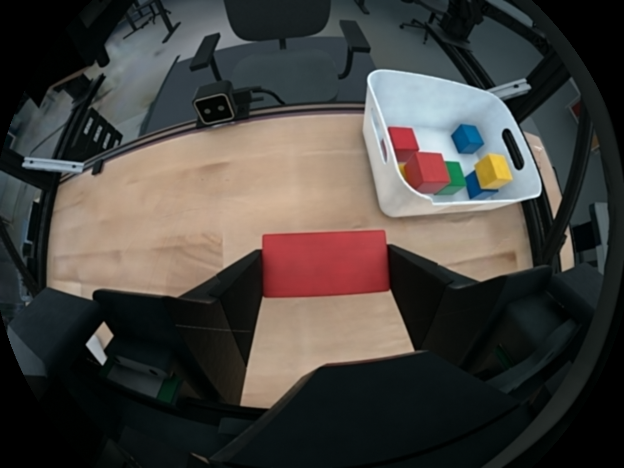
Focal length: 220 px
1. Looking at the gripper, is the blue cube at (x=464, y=136) off to its left or its right?
right
2. which direction should the robot hand go, and how much, to face the red cube at (x=434, y=179) straight on
Use metres. Number only. Count right and down as positive.
0.099, -0.034
3. What side-to-side motion aligns the claw with the yellow cube at (x=492, y=170)? Use metres. Number only. Count right as positive.
0.184
4. Along the line the hand is pointing, how far ahead of the fingertips does the blue cube at (x=464, y=136) lie? Use metres. Number only.
0.142
5. Is the red cube at (x=434, y=179) still farther away than 0.1 m along the line the tool tip is pointing?
no
6. 0.15 m forward along the gripper axis — would that still leave it short of the yellow cube at (x=492, y=170)?
no
